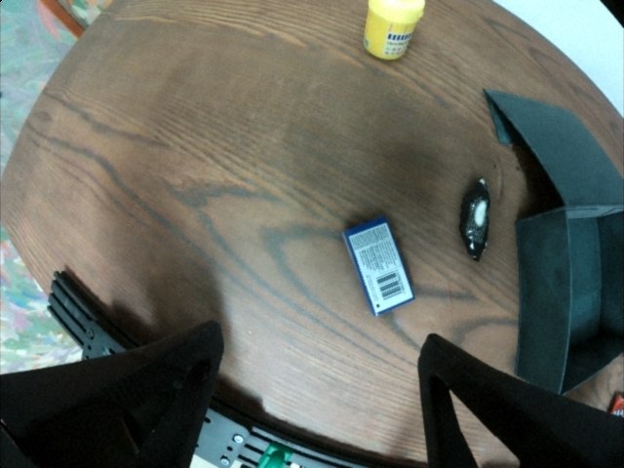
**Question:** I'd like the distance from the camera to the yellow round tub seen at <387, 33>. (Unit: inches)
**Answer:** 8.5 in

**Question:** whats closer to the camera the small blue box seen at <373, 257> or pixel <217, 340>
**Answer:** Pixel <217, 340>

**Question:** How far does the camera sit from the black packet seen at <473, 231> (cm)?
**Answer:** 22.3 cm

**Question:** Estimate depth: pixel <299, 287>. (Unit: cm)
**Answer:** 23.7 cm

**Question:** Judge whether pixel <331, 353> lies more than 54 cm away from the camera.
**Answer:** No

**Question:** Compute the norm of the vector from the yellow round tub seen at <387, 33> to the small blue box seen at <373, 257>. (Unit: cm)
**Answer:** 22.8 cm

